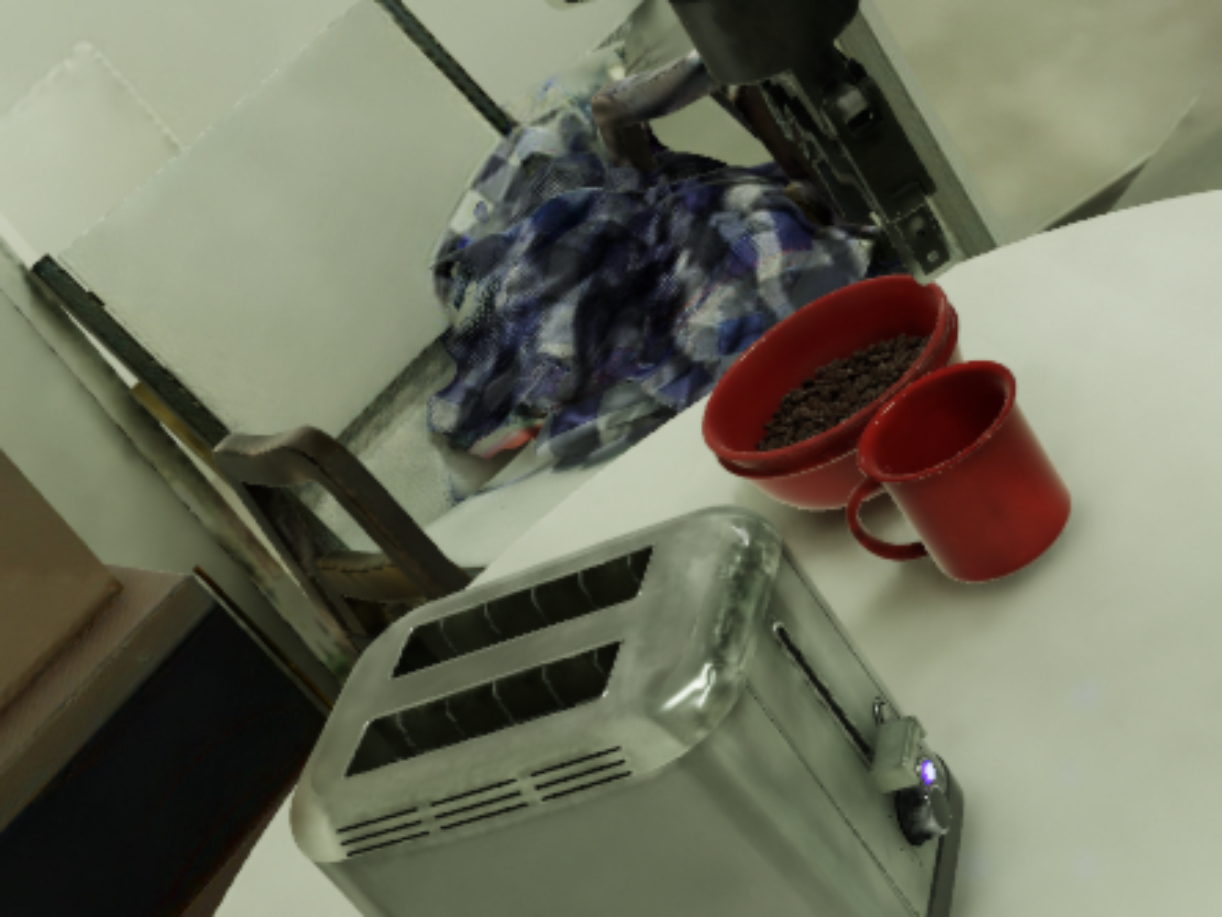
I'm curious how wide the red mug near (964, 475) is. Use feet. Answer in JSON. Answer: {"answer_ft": 0.4}
